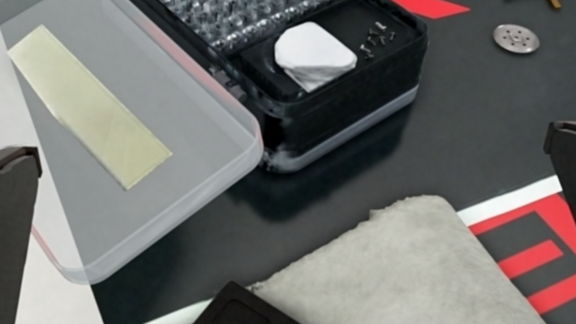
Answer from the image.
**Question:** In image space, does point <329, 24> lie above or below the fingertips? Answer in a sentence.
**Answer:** Point <329, 24> appears above the fingertips in the picture.

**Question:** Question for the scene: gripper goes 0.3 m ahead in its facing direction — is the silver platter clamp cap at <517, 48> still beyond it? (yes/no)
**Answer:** No

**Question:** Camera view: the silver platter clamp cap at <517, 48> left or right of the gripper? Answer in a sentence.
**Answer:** The answer is right.

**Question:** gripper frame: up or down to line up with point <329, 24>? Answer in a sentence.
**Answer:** Move down.

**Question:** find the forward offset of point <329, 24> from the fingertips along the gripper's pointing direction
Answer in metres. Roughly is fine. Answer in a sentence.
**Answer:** That'd be 0.19 m.

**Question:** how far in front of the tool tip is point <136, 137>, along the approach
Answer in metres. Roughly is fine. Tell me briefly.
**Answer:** 0.15 m more.

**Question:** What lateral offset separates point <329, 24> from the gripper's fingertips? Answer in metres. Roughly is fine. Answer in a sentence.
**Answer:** It comes to 0.04 m right.

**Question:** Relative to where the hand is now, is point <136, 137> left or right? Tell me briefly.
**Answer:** Going by the photo, left.

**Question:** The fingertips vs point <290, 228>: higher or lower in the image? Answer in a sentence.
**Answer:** In the image, the fingertips appear higher than point <290, 228>.

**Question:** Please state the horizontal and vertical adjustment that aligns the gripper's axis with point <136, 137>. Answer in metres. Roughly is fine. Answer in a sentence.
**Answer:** Shift 0.05 m left and 0.09 m down.

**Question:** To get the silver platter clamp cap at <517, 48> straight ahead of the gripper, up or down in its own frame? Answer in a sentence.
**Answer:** It's down in the gripper's frame.

